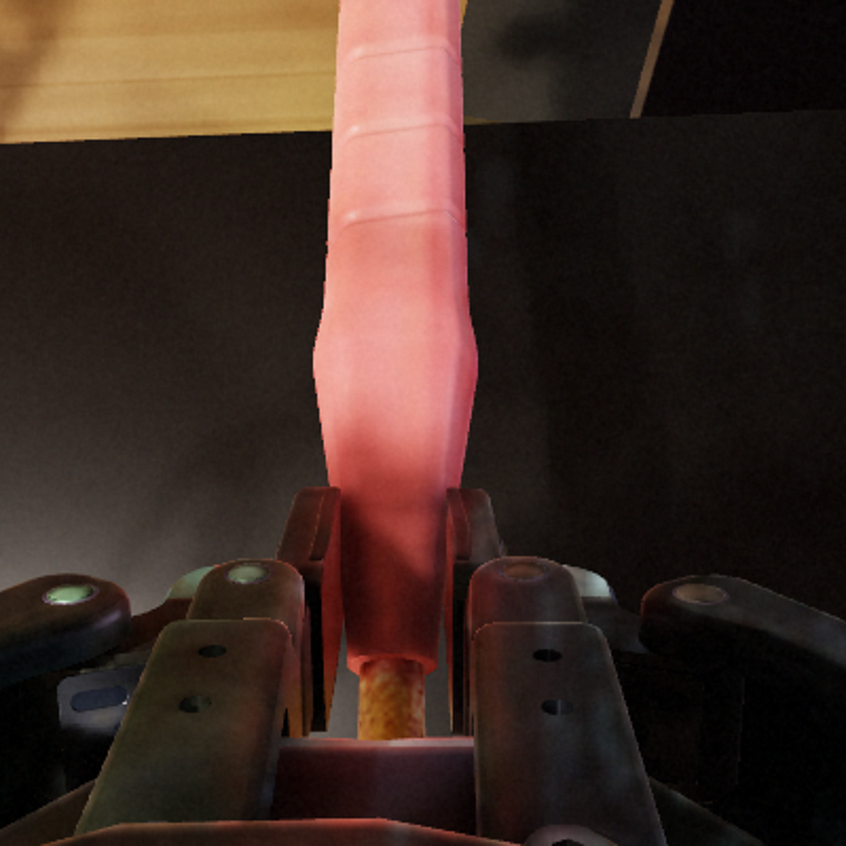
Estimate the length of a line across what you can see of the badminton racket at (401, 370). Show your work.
True size ≈ 2.6 cm
Edges: (313, 370), (477, 370)
Apparent size = 477 - 313 = 164 px
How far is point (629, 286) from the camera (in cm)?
30.2
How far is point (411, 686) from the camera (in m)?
0.153
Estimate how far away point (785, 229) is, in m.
0.305
